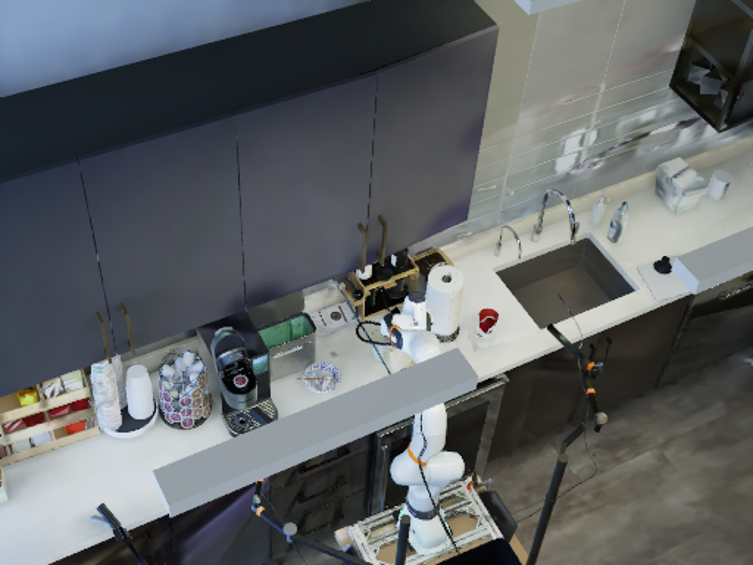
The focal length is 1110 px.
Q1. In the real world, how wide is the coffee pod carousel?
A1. about 0.18 m

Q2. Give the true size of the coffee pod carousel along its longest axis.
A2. about 0.29 m

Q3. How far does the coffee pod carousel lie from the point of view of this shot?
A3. about 4.18 m

